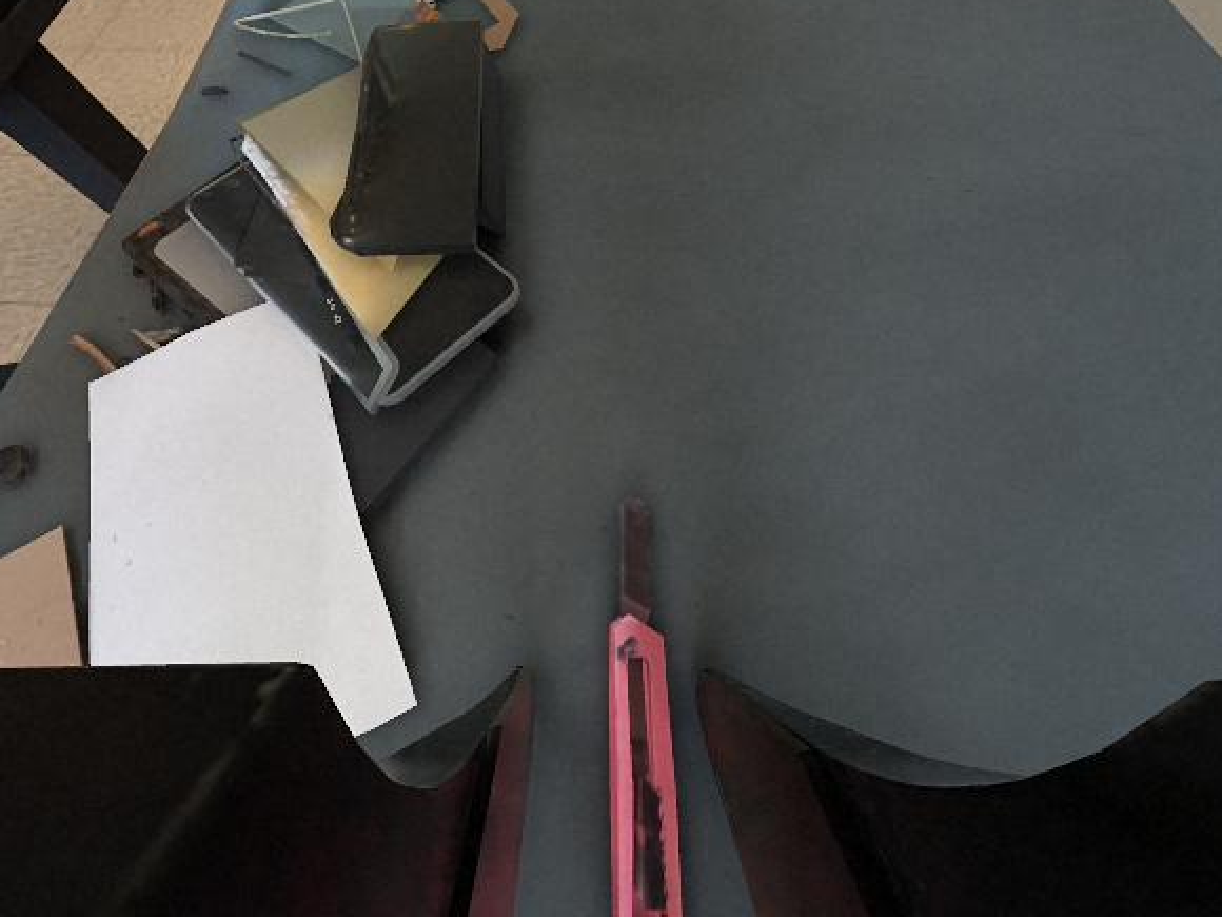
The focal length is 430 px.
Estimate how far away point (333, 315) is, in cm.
15.6
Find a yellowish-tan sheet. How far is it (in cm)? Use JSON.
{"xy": [355, 281], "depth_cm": 15.9}
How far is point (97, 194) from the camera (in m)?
0.338
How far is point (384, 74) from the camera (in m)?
0.193
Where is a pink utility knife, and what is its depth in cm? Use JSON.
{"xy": [631, 644], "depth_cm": 12.3}
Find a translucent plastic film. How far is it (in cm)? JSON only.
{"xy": [378, 3], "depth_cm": 25.9}
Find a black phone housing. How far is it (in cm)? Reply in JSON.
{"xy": [401, 167], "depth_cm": 17.0}
